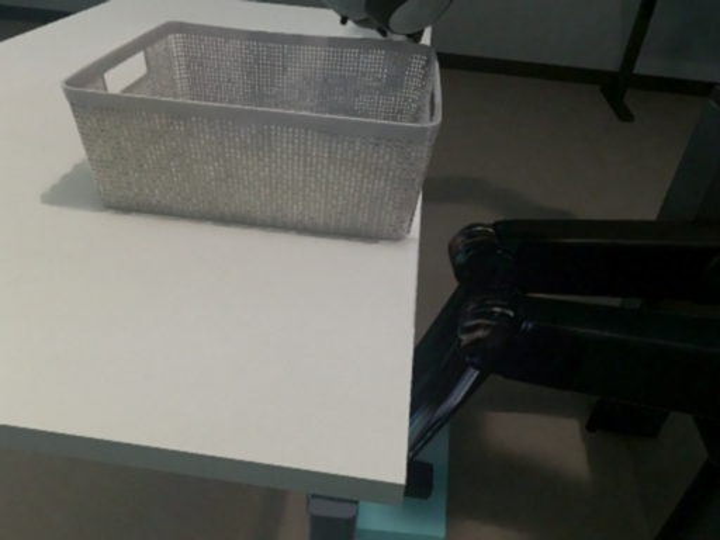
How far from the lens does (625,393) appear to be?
2.695 ft

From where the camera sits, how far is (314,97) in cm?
75.1

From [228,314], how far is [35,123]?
1.579 ft

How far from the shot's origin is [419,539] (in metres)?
1.085

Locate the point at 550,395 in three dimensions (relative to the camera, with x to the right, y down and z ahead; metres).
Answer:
(0.483, 0.319, 1.444)

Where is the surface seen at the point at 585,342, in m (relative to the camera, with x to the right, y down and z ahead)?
(0.313, 0.100, 0.791)

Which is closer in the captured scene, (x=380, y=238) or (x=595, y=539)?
(x=380, y=238)

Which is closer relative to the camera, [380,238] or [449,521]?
[380,238]

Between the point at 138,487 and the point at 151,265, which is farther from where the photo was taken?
the point at 138,487

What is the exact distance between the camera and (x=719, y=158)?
3.181 ft

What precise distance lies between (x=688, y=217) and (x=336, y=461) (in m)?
0.958

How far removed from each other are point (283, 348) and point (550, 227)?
729 millimetres

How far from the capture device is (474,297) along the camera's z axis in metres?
0.875

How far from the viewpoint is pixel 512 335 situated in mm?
813

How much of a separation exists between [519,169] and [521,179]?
10.4 cm

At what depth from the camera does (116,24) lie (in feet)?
3.884

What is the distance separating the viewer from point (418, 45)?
2.304 feet
